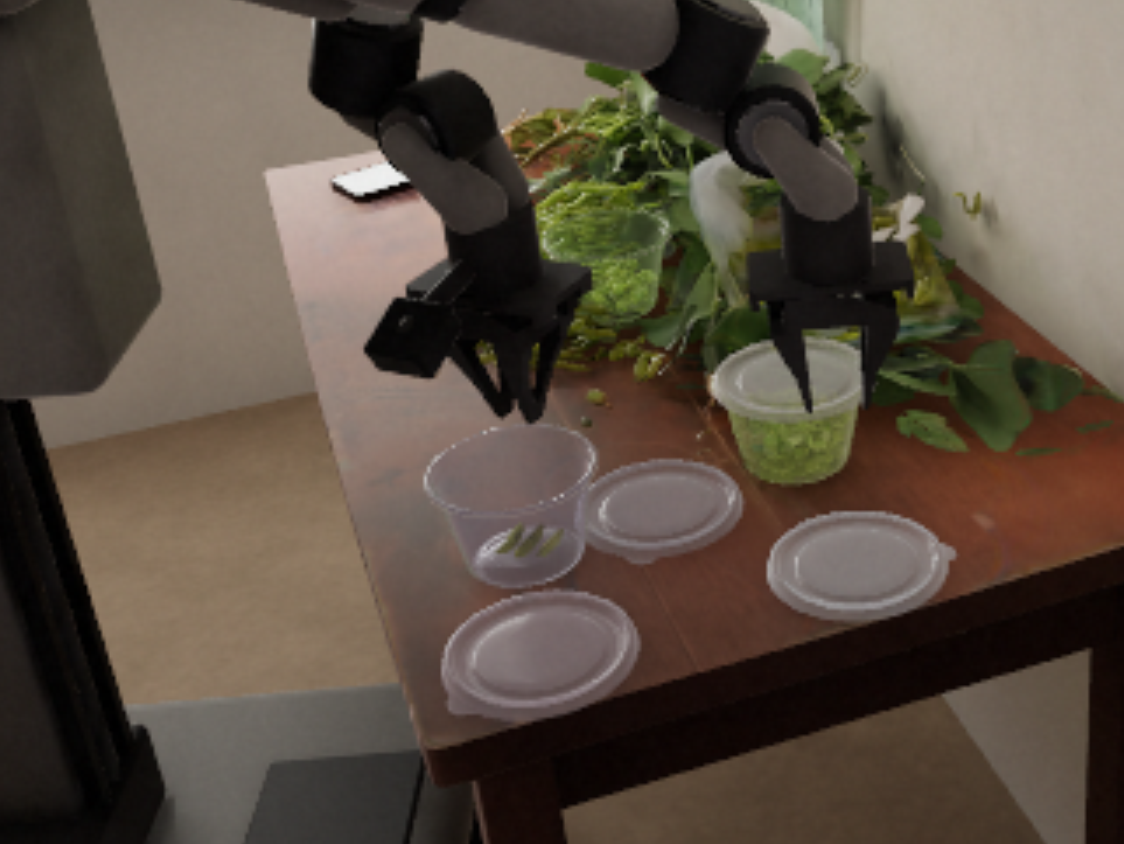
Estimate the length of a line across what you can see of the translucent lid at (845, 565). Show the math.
Actual size ≈ 12.0 cm
Opposite edges: (766, 565), (948, 565)
Apparent size = 948 − 766 = 182 px
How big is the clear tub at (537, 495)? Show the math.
Actual size ≈ 9.9 cm
Opposite edges: (437, 506), (588, 506)
Apparent size = 588 − 437 = 151 px
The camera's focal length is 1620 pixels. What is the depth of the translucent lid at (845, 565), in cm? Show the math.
Distance = focal length × actual size / apparent size = 1620 × 12.0 / 182 = 106.8 cm
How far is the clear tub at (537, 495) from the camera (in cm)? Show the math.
Distance = focal length × actual size / apparent size = 1620 × 9.9 / 151 = 106.2 cm
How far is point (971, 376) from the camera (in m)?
1.25
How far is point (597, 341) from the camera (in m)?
1.40
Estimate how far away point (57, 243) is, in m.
1.11
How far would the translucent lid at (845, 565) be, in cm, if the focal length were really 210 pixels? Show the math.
Distance = focal length × actual size / apparent size = 210 × 12.0 / 182 = 13.8 cm
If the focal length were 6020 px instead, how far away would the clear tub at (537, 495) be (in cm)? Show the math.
Distance = focal length × actual size / apparent size = 6020 × 9.9 / 151 = 394.7 cm
